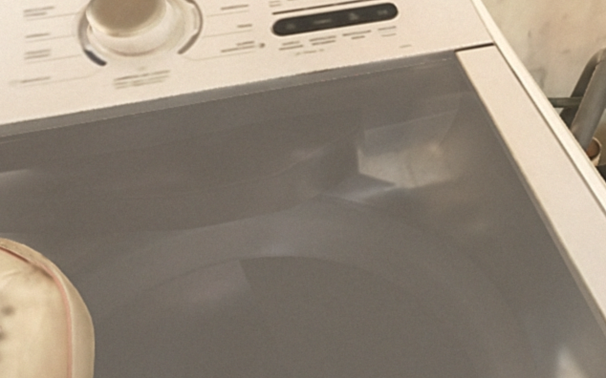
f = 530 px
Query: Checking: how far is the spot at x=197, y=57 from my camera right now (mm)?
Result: 447mm
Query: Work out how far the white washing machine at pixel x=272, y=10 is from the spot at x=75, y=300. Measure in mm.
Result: 285mm
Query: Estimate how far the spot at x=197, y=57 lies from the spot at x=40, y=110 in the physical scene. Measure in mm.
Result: 116mm
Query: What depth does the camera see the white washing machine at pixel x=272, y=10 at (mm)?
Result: 465mm
